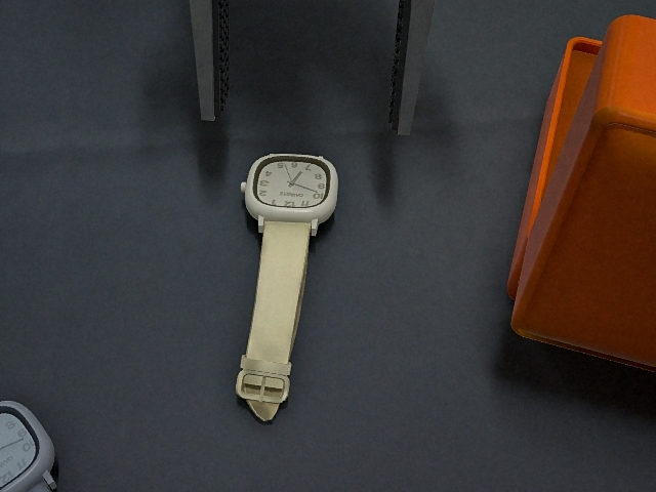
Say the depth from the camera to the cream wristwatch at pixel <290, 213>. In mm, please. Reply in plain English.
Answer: The distance from the camera to the cream wristwatch at pixel <290, 213> is 355 mm.
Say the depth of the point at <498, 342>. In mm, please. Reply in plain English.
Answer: The distance from the camera to the point at <498, 342> is 352 mm.
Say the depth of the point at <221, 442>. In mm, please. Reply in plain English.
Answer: The distance from the camera to the point at <221, 442> is 327 mm.
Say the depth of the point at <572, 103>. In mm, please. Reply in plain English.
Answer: The distance from the camera to the point at <572, 103> is 369 mm.
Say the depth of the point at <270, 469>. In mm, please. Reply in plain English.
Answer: The distance from the camera to the point at <270, 469> is 323 mm.
